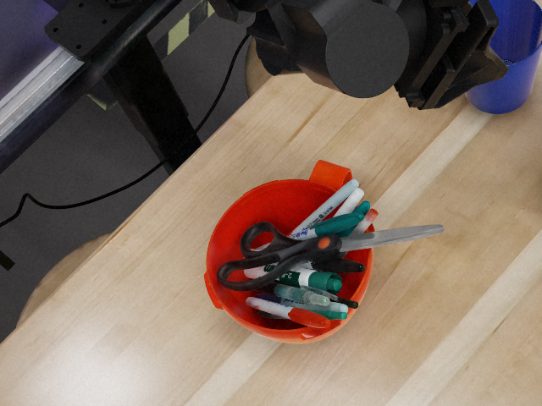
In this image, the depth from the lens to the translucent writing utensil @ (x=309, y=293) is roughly 0.77 meters.
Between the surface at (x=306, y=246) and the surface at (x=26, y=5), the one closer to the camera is the surface at (x=306, y=246).
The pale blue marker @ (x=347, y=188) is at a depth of 0.79 meters.
